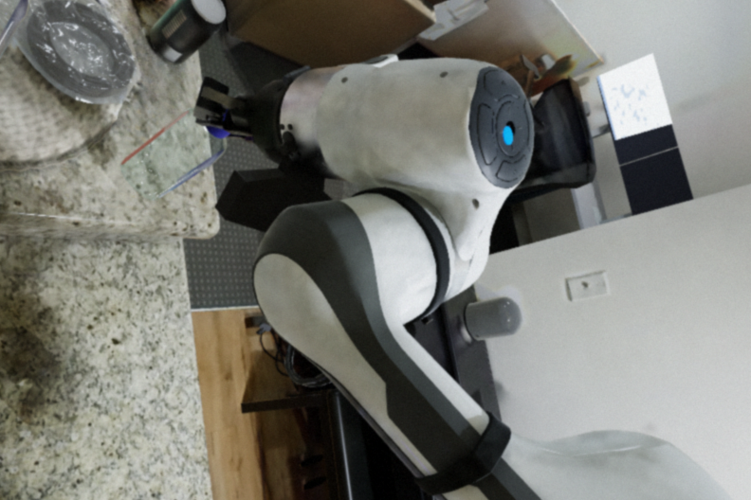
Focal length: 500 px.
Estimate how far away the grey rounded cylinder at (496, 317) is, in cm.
159.5
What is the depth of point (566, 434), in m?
1.584
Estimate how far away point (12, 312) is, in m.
0.664
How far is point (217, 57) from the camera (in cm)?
219.9
